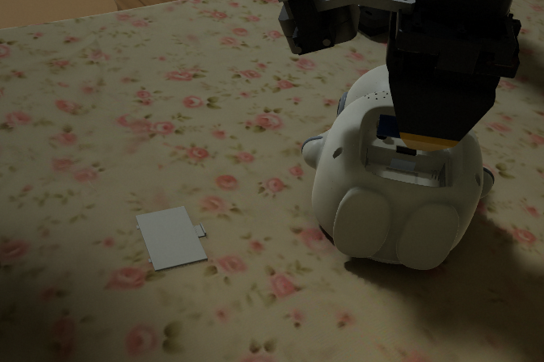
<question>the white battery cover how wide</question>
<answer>about 1.7 in</answer>
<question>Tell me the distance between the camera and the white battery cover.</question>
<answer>about 16.6 in</answer>
